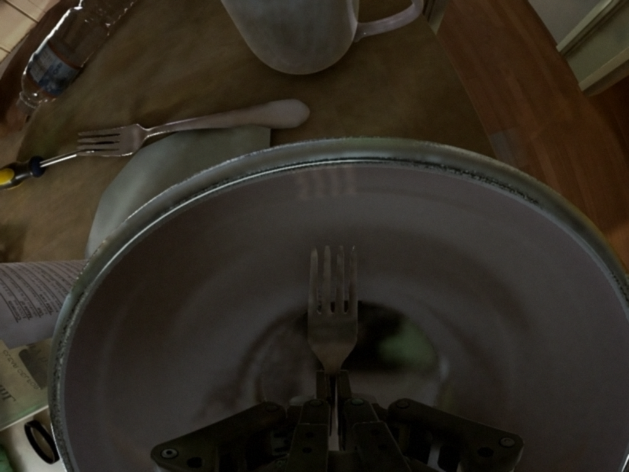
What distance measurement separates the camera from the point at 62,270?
0.155 metres

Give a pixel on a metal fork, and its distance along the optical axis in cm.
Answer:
(322, 329), 16.4 cm

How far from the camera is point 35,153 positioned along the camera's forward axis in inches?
9.76

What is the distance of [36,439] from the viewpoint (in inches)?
9.73

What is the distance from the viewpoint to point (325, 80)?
0.215 metres

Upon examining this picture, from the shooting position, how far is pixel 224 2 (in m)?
0.134

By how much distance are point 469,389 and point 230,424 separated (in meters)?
0.165

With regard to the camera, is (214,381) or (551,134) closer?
(214,381)

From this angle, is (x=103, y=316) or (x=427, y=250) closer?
(x=103, y=316)

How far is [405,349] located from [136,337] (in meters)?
0.167

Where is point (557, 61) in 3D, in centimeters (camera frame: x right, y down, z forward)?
(114.2, -82.1, 103.5)

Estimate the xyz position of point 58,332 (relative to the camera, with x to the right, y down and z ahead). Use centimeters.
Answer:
(-9.3, 3.5, 8.6)

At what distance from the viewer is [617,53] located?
27.91 inches

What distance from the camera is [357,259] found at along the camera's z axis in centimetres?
18.4

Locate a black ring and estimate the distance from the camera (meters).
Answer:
(36, 424), 0.237 meters

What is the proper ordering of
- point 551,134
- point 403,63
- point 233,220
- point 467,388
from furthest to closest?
point 551,134 → point 403,63 → point 467,388 → point 233,220

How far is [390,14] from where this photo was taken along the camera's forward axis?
21.1 cm

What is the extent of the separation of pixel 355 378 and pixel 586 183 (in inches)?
56.82

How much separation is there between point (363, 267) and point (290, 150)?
0.405 feet
